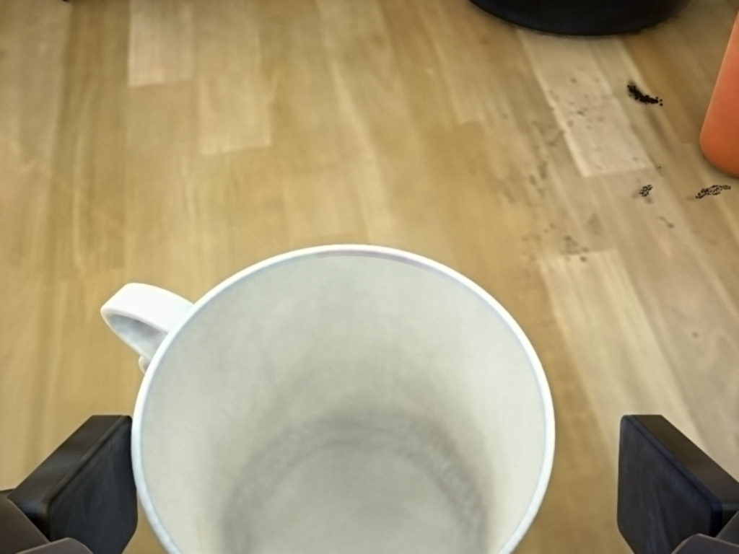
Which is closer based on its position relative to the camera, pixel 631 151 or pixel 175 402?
pixel 175 402

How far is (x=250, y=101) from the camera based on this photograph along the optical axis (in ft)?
1.003

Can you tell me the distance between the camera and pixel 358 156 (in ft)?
0.940

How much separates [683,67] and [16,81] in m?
0.269

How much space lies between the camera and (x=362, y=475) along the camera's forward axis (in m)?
0.200

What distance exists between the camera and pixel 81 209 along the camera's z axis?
0.274m

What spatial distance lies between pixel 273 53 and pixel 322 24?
1.07 inches

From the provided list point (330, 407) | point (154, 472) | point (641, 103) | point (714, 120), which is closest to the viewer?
point (154, 472)

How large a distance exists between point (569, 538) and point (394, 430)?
5.4 centimetres

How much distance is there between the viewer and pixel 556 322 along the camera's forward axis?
0.795 ft

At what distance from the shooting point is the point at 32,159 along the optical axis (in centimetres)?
28.9

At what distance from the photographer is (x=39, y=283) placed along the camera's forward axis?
0.255 metres

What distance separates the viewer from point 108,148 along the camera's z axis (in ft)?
0.956

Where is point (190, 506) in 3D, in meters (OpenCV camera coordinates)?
(-0.036, 0.046, 0.157)

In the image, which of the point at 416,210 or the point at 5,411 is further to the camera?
the point at 416,210

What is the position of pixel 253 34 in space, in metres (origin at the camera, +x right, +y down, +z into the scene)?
(-0.049, -0.103, 0.331)

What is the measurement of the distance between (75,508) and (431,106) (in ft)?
0.743

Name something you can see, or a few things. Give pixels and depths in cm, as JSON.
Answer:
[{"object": "white mug", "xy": [232, 431], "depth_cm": 17.8}]
